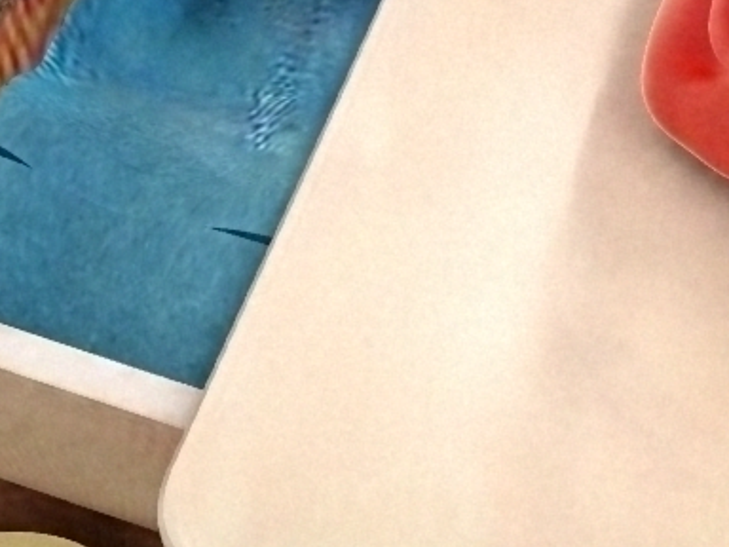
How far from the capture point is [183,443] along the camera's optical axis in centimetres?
11.2

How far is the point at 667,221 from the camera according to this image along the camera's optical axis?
0.13 meters

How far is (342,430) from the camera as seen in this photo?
0.372ft

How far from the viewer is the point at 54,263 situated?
0.18 meters

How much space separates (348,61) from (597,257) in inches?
3.40

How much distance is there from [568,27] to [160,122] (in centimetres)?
9.0

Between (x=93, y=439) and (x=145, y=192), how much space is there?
0.05 meters

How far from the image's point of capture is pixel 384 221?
125mm

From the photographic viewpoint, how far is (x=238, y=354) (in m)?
0.12

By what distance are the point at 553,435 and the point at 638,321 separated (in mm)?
18

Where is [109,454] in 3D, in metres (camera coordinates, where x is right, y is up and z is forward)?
(-0.039, -0.027, 0.155)

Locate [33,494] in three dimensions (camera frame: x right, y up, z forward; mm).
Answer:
(-67, -44, 206)

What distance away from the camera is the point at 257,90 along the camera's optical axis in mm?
198

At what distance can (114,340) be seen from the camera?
17.4 cm

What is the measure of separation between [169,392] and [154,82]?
0.308 ft

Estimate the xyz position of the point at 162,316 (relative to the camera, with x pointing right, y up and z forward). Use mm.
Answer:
(-34, -7, 171)

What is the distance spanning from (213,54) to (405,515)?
124 millimetres

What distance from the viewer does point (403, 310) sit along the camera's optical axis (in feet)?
0.39
